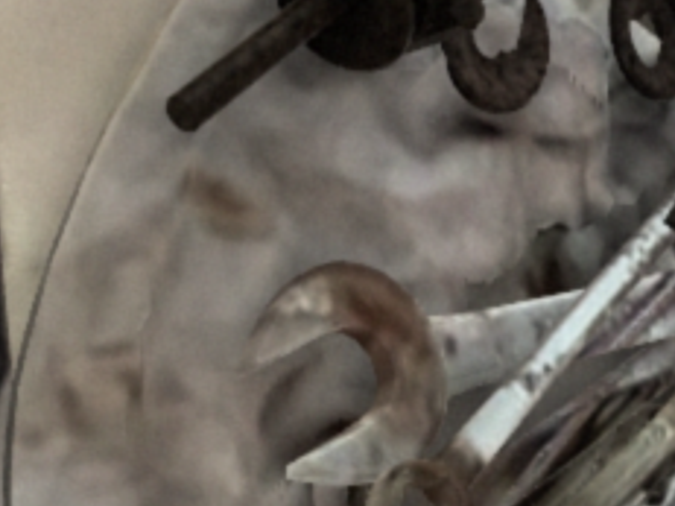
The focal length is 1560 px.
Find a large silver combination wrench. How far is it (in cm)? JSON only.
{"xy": [401, 431], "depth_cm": 27.9}
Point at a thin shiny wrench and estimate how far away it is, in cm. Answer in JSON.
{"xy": [620, 276], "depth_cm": 32.3}
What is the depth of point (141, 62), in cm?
26.4
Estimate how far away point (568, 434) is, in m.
0.324
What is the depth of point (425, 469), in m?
0.270
